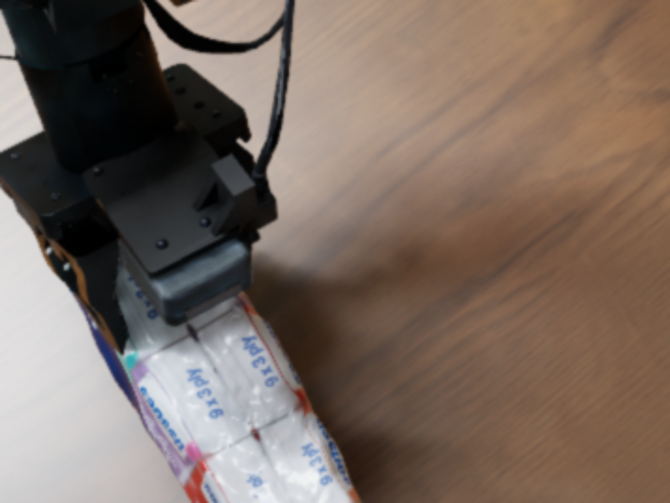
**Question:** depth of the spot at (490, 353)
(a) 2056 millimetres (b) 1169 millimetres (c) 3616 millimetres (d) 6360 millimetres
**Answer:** b

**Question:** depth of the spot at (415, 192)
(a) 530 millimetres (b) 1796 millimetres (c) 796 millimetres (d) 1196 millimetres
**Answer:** d

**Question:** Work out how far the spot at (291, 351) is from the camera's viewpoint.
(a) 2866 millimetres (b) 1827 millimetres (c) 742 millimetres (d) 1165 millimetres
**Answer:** d

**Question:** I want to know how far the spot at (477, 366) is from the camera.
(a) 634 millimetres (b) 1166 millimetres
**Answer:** b

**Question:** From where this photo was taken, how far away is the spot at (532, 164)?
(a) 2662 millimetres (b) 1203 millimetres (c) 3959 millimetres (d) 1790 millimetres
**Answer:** b

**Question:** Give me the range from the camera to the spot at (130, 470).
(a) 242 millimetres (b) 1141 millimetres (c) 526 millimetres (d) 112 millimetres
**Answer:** b

